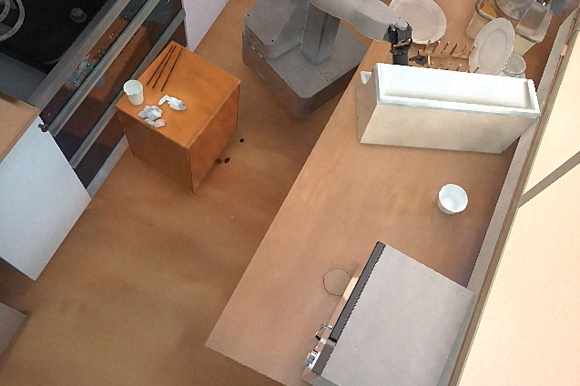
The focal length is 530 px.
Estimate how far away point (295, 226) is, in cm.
178.6
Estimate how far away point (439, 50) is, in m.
2.17
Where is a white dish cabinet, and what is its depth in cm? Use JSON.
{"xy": [419, 103], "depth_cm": 172.5}
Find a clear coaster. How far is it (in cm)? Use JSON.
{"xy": [330, 281], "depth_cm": 174.3}
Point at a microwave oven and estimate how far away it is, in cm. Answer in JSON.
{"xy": [391, 326], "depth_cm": 146.3}
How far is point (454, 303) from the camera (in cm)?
152.5
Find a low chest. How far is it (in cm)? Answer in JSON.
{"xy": [212, 113], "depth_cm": 222.1}
